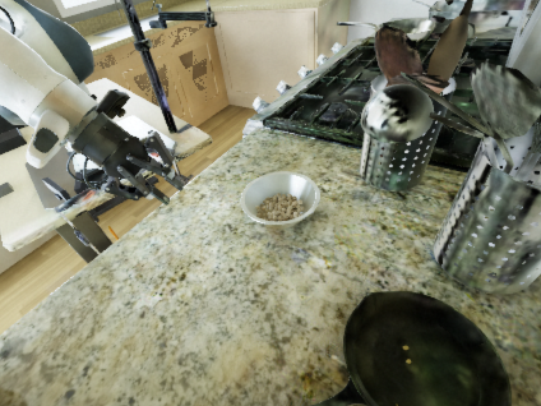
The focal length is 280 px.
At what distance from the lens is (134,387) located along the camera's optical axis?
0.332 meters

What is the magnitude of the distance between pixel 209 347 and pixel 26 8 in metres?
0.573

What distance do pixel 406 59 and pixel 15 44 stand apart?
1.690ft

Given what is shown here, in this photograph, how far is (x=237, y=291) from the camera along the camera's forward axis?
419 mm

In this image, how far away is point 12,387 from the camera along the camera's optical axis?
341mm

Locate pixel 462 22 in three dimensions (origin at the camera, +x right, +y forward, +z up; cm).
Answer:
(25.2, 39.5, 23.8)

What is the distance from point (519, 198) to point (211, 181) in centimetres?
51.1

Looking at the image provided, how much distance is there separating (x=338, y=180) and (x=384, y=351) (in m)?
0.335

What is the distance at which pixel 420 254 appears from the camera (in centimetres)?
44.0

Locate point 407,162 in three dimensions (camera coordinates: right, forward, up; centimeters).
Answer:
(23.3, 49.8, 6.8)

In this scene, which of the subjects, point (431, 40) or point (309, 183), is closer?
point (309, 183)

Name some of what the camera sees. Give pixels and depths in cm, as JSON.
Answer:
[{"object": "silver metal bowl", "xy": [292, 184], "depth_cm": 54.4}, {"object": "small black frying pan", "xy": [410, 350], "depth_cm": 33.9}, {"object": "black stove cooktop", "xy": [269, 121], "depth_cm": 76.8}]

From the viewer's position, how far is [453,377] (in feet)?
1.036

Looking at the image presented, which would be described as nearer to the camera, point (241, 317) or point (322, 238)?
point (241, 317)

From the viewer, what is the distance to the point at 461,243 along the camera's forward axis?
14.51 inches

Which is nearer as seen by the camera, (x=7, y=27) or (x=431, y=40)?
(x=7, y=27)

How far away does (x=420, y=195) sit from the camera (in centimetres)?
53.3

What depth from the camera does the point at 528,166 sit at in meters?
0.348
